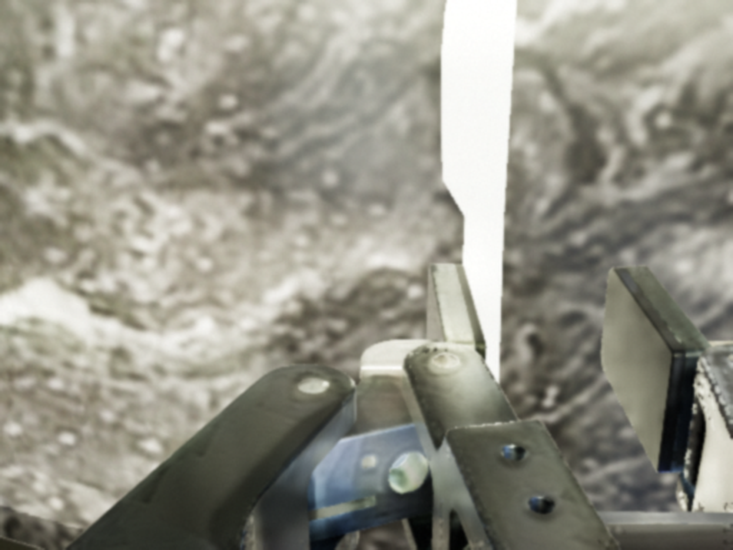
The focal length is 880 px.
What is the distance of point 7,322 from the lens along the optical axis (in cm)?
25.1

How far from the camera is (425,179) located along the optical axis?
8.28 inches

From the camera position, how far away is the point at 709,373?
4.73 inches

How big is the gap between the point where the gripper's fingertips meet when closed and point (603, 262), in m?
0.048

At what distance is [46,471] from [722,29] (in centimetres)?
22.3

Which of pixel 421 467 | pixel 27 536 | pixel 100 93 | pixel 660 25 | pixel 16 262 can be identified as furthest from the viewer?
pixel 27 536

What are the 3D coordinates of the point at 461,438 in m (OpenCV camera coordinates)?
(0.011, 0.018, 0.097)

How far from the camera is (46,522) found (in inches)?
10.92

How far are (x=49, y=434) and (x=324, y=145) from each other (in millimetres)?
127

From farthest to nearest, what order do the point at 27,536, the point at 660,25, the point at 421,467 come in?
the point at 27,536, the point at 660,25, the point at 421,467

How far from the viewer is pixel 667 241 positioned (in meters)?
0.205

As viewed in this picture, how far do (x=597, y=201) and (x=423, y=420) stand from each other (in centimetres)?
11.0

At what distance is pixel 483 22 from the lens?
0.624 ft

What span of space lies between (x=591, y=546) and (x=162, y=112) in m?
0.167

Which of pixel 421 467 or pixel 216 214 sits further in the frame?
pixel 216 214

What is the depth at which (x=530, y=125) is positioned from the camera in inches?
7.90

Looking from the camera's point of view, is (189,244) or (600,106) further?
(189,244)

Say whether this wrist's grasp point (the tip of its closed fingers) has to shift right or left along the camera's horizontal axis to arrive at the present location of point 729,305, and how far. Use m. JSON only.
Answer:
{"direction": "right", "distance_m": 0.054}

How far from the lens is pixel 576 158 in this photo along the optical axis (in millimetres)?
201

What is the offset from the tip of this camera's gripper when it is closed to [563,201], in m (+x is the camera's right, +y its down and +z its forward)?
(0.014, -0.024, 0.036)

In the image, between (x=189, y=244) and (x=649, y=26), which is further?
(x=189, y=244)

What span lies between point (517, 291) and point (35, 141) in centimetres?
13.0

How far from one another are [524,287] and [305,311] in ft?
0.188

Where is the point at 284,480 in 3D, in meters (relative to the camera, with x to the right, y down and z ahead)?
(-0.009, 0.024, 0.101)

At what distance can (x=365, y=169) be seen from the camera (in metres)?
0.212

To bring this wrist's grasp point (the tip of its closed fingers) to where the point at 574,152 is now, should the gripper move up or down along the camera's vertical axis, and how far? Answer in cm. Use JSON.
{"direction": "up", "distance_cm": 3.5}

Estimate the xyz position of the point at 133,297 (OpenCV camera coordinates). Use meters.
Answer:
(-0.064, 0.006, 0.239)
